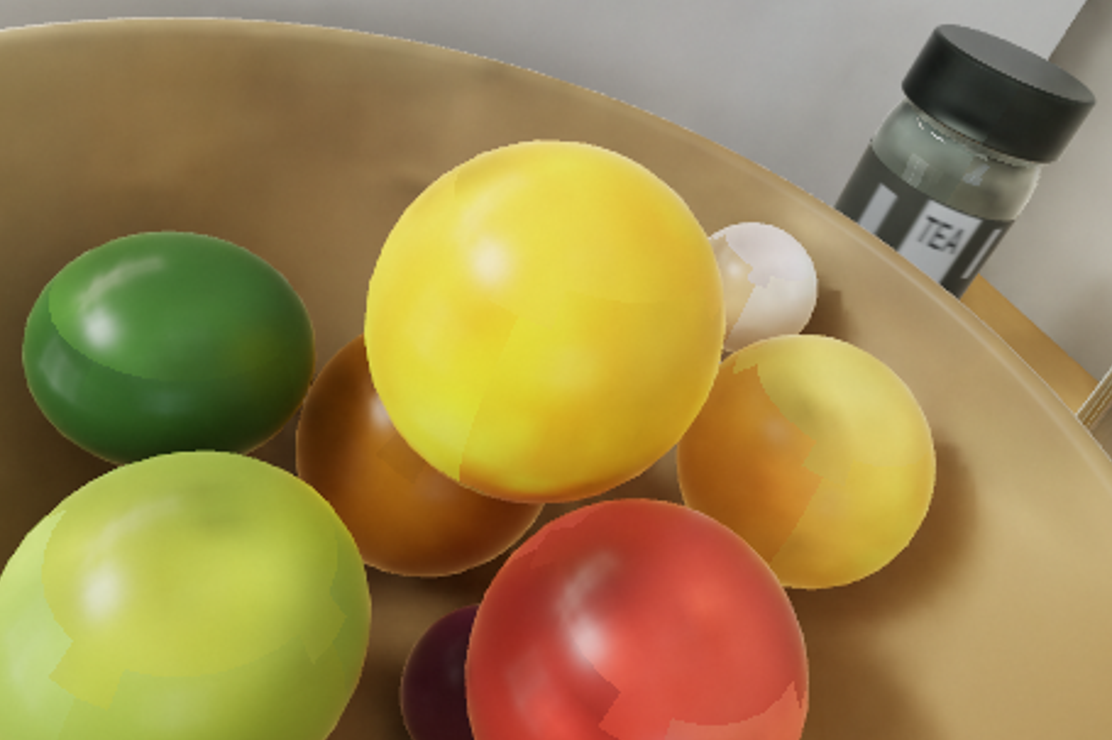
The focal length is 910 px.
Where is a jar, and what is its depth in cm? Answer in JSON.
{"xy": [1005, 101], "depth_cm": 32.0}
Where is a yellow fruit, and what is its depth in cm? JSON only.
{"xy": [558, 340], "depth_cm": 16.3}
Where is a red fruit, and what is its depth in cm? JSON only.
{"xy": [690, 692], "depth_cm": 15.1}
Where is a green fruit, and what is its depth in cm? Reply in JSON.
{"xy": [191, 702], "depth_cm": 13.2}
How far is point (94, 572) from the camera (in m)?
0.135
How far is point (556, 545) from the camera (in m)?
0.171
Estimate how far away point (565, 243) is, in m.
0.165
